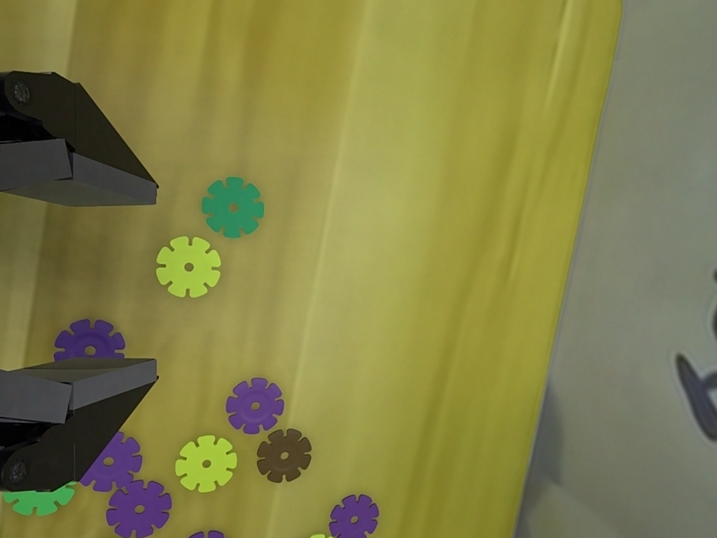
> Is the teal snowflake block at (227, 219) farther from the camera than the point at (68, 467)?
Yes.
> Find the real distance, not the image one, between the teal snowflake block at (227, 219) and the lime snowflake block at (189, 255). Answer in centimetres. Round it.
About 3 cm.
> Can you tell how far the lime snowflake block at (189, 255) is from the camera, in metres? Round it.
About 0.28 m.
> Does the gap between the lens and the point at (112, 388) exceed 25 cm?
No.
